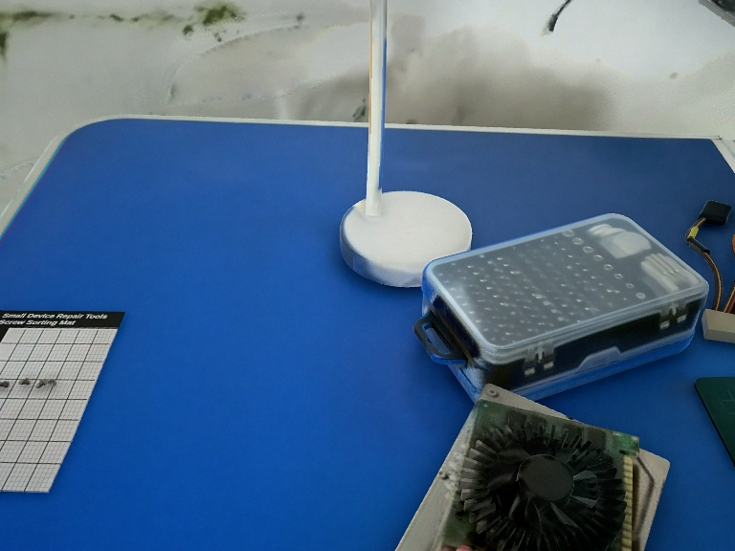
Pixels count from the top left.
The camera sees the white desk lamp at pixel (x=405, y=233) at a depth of 53.1 centimetres.
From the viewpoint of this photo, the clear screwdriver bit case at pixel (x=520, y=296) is 43.6 centimetres away.
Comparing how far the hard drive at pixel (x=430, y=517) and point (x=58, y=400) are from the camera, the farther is point (x=58, y=400).
